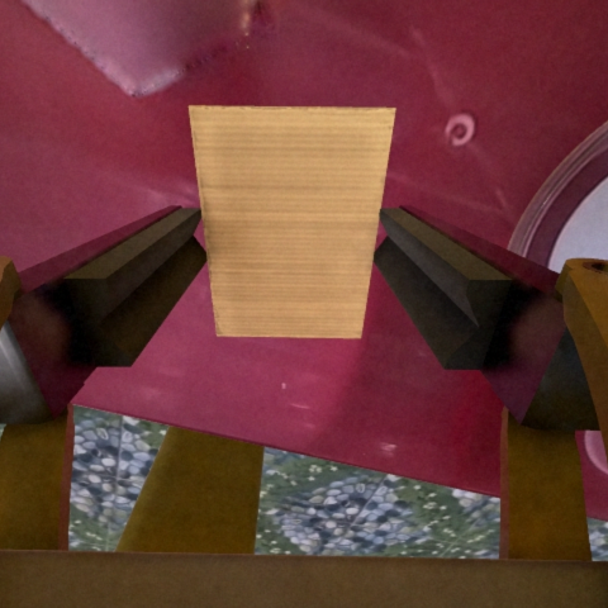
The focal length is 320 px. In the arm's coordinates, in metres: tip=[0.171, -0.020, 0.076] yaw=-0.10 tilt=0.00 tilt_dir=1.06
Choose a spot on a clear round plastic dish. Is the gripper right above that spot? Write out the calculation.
Clear round plastic dish: pixel (584, 210)
Spot straight below the gripper: (290, 218)
Error right in the image ≈ 0.130 m
Error up in the image ≈ 0.004 m
Image right, in the arm's axes = (cos(yaw), sin(yaw)) = (cos(-0.10), sin(-0.10)) = (0.995, -0.100)
Image up, in the arm's axes = (-sin(yaw), cos(yaw)) = (0.100, 0.995)
Move = error right · image right + error up · image up = 0.130 · (0.995, -0.100) + 0.004 · (0.100, 0.995) = (0.130, -0.009) m
Target = tip + move = (0.171, -0.020) + (0.130, -0.009) = (0.301, -0.029) m
Distance to move = √(0.130² + (-0.009)²) = 0.130 m
Lined up (within 0.02 m)? 0.130 ≥ 0.02, so no
